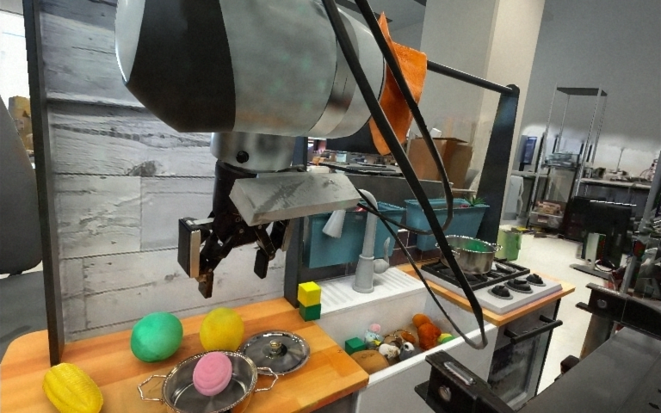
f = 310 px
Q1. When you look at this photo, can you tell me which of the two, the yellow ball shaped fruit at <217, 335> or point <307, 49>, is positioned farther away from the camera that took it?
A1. The yellow ball shaped fruit at <217, 335>.

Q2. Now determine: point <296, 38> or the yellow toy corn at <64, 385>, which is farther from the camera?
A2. The yellow toy corn at <64, 385>.

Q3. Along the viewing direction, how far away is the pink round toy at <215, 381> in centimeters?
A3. Approximately 33.9 centimetres.

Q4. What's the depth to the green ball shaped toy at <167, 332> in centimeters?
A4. Approximately 39.9 centimetres.

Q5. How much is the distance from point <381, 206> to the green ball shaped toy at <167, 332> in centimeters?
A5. Approximately 54.5 centimetres.

